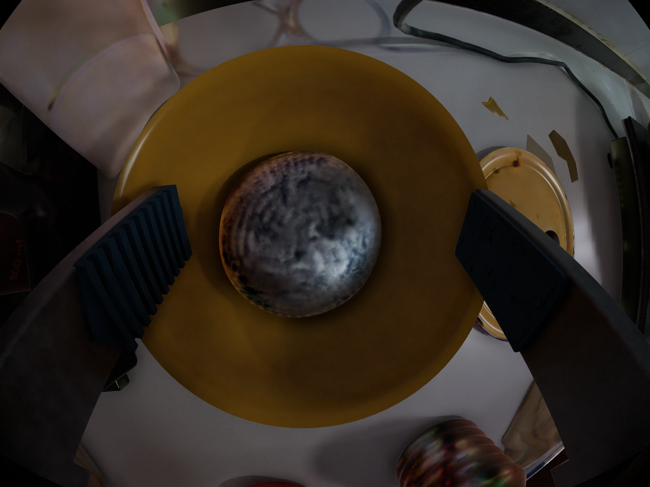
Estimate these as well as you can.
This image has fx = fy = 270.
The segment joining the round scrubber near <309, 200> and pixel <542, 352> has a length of 10 centimetres.
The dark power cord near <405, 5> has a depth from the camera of 8 centimetres.
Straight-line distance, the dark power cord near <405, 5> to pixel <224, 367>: 17 centimetres.
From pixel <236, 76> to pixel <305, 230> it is 7 centimetres.
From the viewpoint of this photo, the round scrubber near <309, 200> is 12 centimetres away.
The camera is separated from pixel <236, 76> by 8 centimetres.
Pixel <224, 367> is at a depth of 10 centimetres.
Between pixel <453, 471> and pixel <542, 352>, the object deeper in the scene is pixel <453, 471>.
